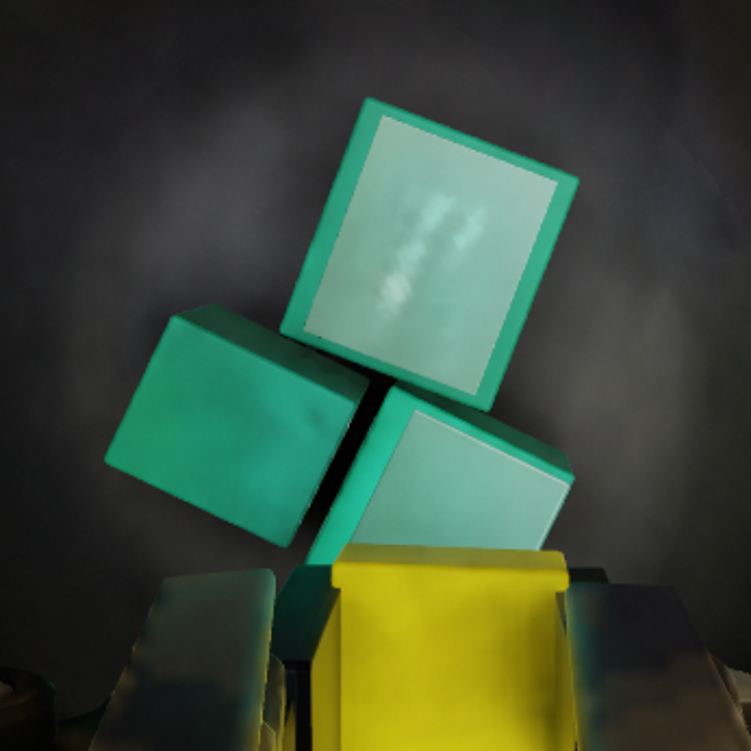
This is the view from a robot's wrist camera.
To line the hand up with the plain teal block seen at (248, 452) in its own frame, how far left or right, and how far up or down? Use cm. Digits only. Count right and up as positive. -3.2, 1.7
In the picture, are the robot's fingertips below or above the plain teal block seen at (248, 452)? below
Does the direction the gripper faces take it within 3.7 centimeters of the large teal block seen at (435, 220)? no
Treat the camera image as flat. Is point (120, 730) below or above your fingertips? below
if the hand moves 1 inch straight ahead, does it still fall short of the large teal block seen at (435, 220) yes
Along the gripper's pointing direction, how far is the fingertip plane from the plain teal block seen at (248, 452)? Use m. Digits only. 0.042
